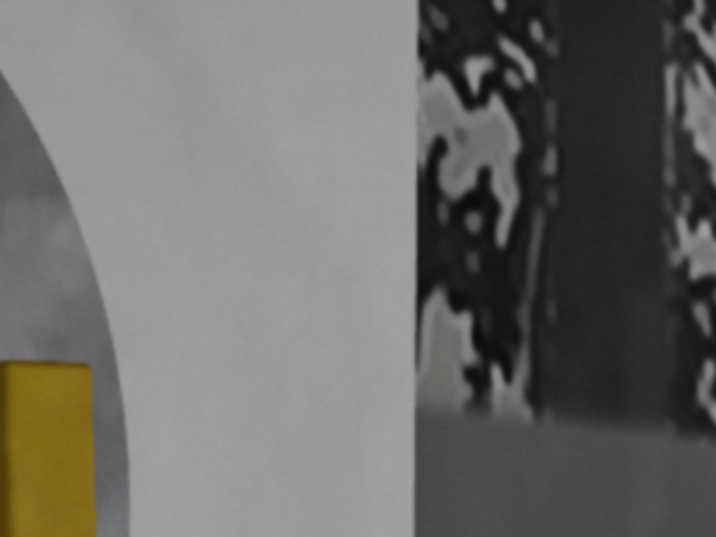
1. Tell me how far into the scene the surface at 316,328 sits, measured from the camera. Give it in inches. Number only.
25.1
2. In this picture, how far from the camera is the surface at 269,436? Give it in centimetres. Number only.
60.7
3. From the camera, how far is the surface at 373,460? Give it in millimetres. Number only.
664
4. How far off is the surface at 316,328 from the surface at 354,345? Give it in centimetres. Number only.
2.6
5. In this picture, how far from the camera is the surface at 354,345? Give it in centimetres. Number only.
65.9
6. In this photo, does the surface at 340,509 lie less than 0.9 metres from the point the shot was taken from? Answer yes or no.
Yes
